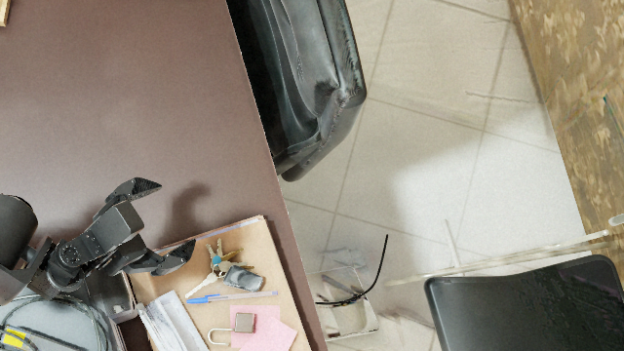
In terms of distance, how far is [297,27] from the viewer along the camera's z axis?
176.9 centimetres

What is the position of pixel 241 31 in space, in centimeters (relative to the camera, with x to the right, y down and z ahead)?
(-13.6, -27.6, 217.0)

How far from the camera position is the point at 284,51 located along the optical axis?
2.000m

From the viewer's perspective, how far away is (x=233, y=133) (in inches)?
77.94

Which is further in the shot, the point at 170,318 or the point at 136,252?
the point at 170,318

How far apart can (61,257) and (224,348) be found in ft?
1.443

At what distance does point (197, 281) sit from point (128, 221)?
395 mm

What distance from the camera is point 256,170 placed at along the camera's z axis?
197.1 centimetres

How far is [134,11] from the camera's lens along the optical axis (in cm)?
200.6

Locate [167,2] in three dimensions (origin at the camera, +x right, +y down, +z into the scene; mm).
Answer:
(-258, -308, 2015)

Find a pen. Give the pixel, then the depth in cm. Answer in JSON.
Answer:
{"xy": [221, 297], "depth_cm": 187.8}

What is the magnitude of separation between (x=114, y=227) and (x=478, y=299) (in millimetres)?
1017

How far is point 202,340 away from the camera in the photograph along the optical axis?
1858 millimetres

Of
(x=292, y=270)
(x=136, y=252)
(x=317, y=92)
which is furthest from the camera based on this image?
(x=292, y=270)

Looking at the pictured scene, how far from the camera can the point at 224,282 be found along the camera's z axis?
6.158ft

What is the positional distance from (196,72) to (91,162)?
24.2 centimetres

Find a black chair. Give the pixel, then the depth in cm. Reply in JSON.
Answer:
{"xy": [590, 295], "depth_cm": 234.4}

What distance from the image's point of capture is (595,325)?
2333mm
